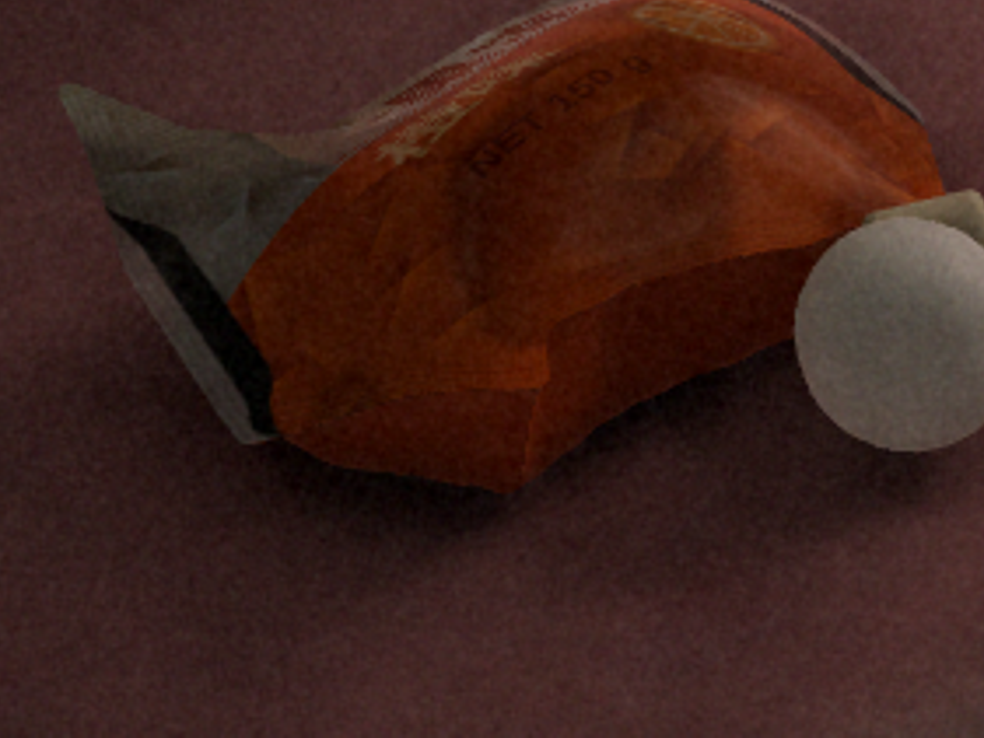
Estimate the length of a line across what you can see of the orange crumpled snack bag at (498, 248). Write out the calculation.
Real size: about 9.3 cm
Endpoints: (151, 314), (938, 166)
Apparent size = sqrt((938 - 151)^2 + (314 - 166)^2) = 801 px
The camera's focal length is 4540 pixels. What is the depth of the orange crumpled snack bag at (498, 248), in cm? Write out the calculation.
Depth = focal length * real size / apparent size = 4540 * 9.3 / 801 = 52.7 cm
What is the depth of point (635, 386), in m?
0.52
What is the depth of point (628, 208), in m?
0.51
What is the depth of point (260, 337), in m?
0.52
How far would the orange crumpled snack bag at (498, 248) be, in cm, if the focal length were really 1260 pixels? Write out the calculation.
Depth = focal length * real size / apparent size = 1260 * 9.3 / 801 = 14.6 cm
